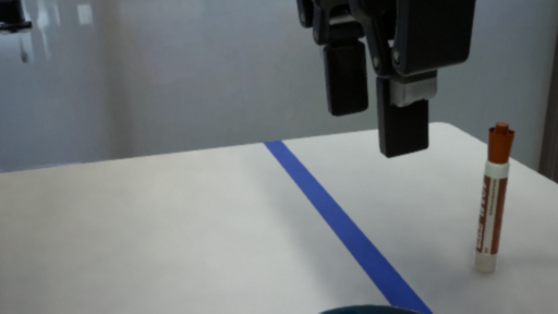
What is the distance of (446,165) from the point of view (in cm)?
68.4

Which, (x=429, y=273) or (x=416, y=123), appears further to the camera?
(x=429, y=273)

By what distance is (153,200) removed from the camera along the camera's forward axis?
24.10 inches

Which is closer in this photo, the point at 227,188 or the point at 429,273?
the point at 429,273

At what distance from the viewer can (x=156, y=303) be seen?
0.445m

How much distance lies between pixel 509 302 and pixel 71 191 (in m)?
0.439

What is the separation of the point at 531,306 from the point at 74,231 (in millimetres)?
389

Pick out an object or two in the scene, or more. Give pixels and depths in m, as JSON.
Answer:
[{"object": "marker", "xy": [486, 262], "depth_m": 0.470}]

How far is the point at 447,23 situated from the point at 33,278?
1.288 ft

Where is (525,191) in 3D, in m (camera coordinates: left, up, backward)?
(-0.252, -0.035, -0.615)

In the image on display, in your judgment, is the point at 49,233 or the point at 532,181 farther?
the point at 532,181

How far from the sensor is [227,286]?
1.525 feet

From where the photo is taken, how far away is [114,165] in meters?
0.702

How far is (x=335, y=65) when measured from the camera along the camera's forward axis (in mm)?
317

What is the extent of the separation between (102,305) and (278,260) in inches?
5.61

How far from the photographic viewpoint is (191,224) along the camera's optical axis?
1.843 feet

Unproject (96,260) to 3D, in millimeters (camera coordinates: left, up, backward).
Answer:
(153, -86, -505)

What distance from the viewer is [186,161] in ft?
2.323
